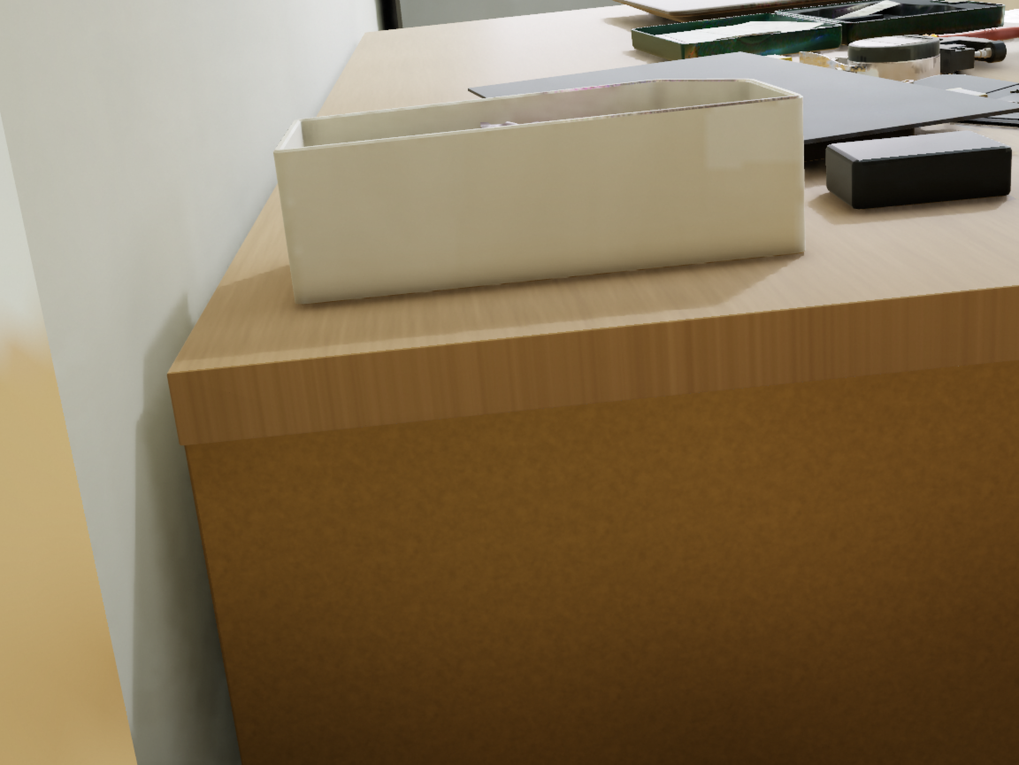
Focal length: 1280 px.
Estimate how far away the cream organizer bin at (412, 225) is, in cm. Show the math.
Actual size ≈ 18.3 cm
Edge pixels: (282, 212), (804, 158)
Apparent size = √((804 - 282)² + (212 - 158)²) = 525 px
Distance = focal length × actual size / apparent size = 1280 × 18.3 / 525 = 44.6 cm
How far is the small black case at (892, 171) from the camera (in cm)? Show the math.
Actual size ≈ 7.1 cm
Edge pixels: (826, 178), (1011, 160)
Apparent size = √((1011 - 826)² + (178 - 160)²) = 186 px
Distance = focal length × actual size / apparent size = 1280 × 7.1 / 186 = 48.9 cm
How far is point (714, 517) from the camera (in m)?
0.426
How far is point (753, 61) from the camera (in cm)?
84.1
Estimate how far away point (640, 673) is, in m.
0.444
